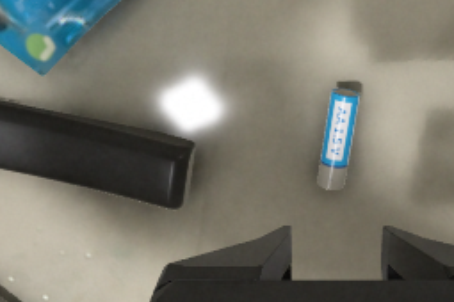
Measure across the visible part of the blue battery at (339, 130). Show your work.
Actual span ≈ 5.0 cm
Opposite edges: (330, 189), (346, 88)
Apparent span = √((346 − 330)² + (189 − 88)²) = 102 px
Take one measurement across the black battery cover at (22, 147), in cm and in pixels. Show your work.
Actual span ≈ 3.4 cm
Opposite edges: (17, 172), (31, 106)
Apparent span = √((31 − 17)² + (172 − 106)²) = 67 px
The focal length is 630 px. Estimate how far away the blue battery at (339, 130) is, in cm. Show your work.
Depth = focal length × actual span ÷ apparent span = 630 × 5.0 ÷ 102 = 30.9 cm
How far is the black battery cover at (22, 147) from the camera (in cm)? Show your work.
Depth = focal length × actual span ÷ apparent span = 630 × 3.4 ÷ 67 = 32.0 cm
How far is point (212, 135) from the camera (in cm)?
31.7
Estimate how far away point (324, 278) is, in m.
0.349
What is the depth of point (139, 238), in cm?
34.1
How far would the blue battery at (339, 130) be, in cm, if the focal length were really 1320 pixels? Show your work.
Depth = focal length × actual span ÷ apparent span = 1320 × 5.0 ÷ 102 = 64.7 cm
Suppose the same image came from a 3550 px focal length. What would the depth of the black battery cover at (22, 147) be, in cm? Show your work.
Depth = focal length × actual span ÷ apparent span = 3550 × 3.4 ÷ 67 = 180.1 cm
